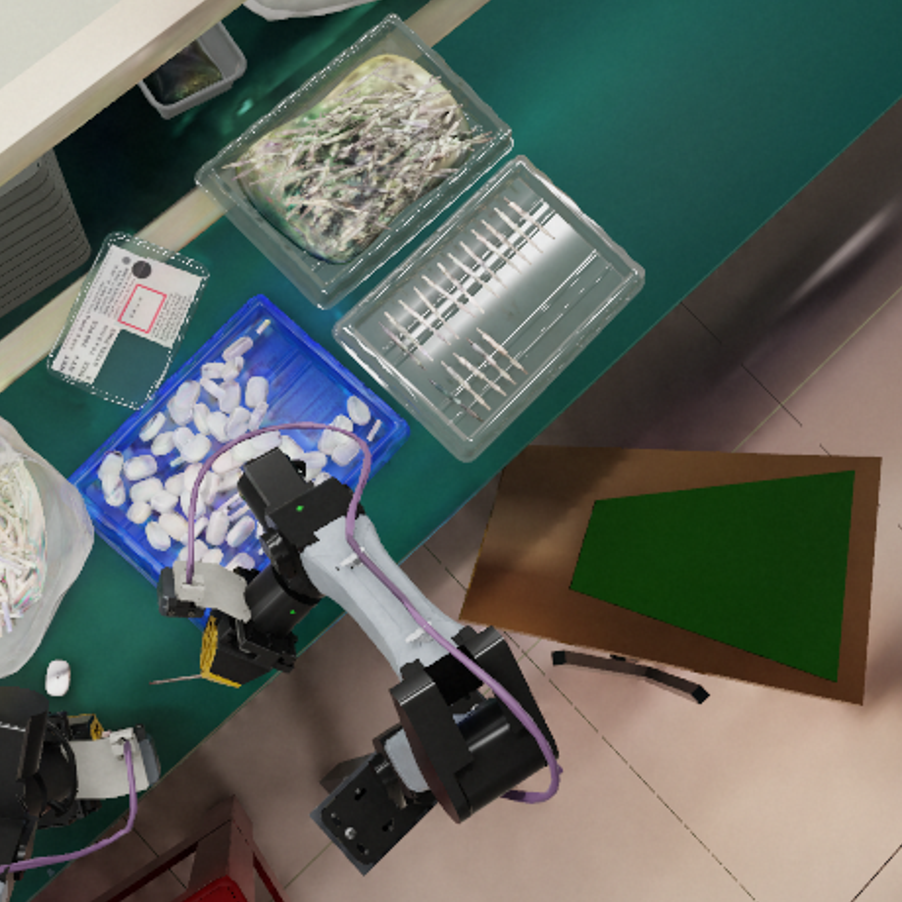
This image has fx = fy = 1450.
**Would you mind estimating how wide the clear tray at pixel x=587, y=277 is?
(A) 0.7 feet
(B) 1.2 feet
(C) 0.4 feet
(D) 0.2 feet**
A

**Would you mind estimating how wide the clear rectangular container at pixel x=118, y=359 is?
(A) 0.4 feet
(B) 0.6 feet**
A

**What is the true length of the clear tray at pixel x=587, y=277, not its size in pixels?
(A) 1.0 feet
(B) 0.7 feet**
A

